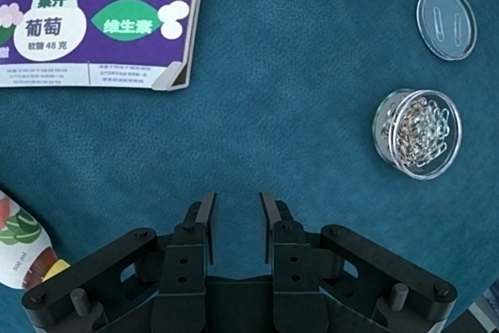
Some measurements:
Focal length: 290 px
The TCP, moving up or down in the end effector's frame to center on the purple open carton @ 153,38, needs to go 96 mm up.
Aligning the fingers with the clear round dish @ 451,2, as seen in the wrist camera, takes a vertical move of 146 mm up.
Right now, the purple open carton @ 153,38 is 113 mm from the gripper tips.
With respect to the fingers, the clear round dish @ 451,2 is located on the right.
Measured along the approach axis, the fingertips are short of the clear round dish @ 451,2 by 53 mm.
